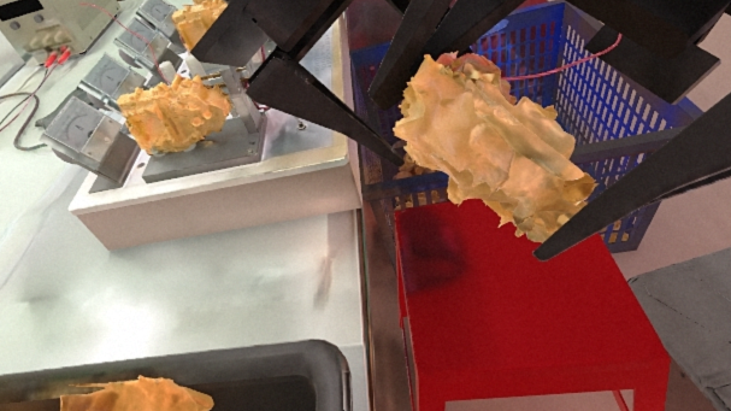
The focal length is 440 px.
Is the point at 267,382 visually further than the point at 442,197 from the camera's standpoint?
No

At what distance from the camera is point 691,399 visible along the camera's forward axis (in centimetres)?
78.0

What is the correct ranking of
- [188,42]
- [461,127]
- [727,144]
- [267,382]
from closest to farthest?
[727,144] < [461,127] < [267,382] < [188,42]

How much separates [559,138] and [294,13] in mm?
110

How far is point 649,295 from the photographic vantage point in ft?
2.804

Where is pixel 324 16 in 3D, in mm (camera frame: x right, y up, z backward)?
(-21, 95, -207)

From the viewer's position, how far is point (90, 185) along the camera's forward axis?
0.424 m

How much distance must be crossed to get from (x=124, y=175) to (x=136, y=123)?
0.065 metres

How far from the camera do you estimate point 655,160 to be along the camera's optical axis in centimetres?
10.5

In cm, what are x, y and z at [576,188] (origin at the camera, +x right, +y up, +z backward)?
(6.9, 0.7, -15.7)

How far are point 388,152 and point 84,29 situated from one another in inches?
40.15

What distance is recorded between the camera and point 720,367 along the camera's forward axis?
30.14 inches

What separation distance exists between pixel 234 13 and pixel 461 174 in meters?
0.112

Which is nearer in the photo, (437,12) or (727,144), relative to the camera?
(727,144)

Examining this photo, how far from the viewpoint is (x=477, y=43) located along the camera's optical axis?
133.7 cm

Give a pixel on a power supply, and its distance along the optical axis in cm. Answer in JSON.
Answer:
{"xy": [35, 19], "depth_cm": 80.6}

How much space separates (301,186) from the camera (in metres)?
0.402

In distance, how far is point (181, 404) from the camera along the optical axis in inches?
9.48
